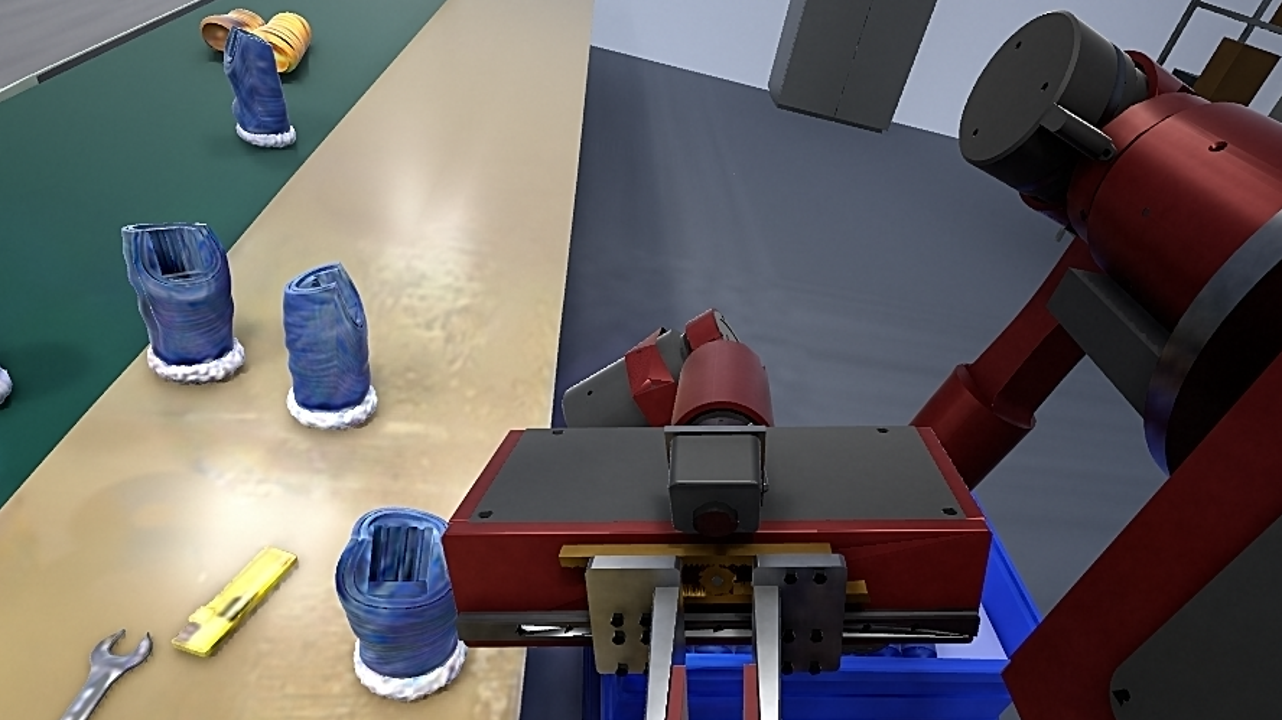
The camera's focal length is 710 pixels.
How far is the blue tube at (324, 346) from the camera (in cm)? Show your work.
Actual size ~ 14.4 cm
Endpoints: (314, 268), (336, 429)
Size in the image = sqrt((336 - 314)**2 + (429 - 268)**2) = 162 px
Depth = focal length * actual size / size in the image = 710 * 14.4 / 162 = 63.1 cm
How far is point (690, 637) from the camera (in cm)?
21.4
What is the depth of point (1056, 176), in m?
0.39
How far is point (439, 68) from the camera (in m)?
1.49
